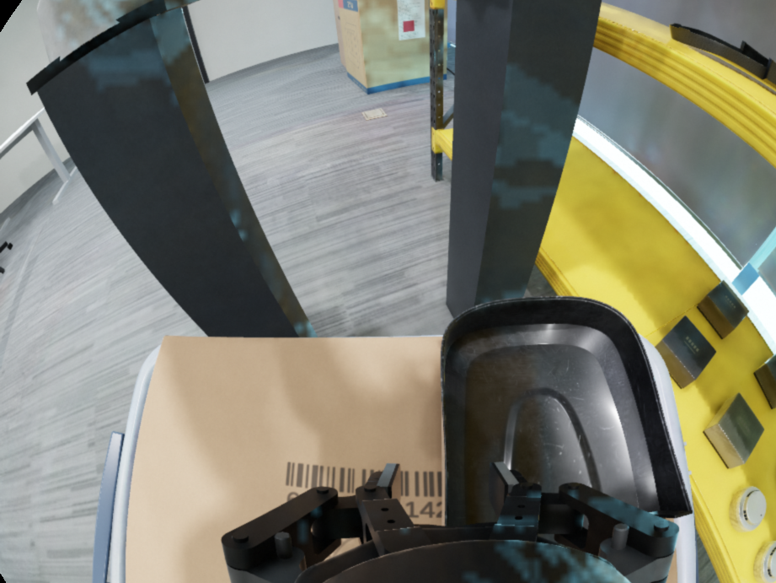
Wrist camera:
the spot at pixel column 523, row 331 offset left or right of the gripper:
Right by 6.3 cm.
fingertip approach distance the spot at pixel column 523, row 331:
8.4 cm.
the spot at pixel column 221, row 396 relative offset (hand frame):
Left by 17.3 cm, up by 2.9 cm, forward by 6.9 cm.
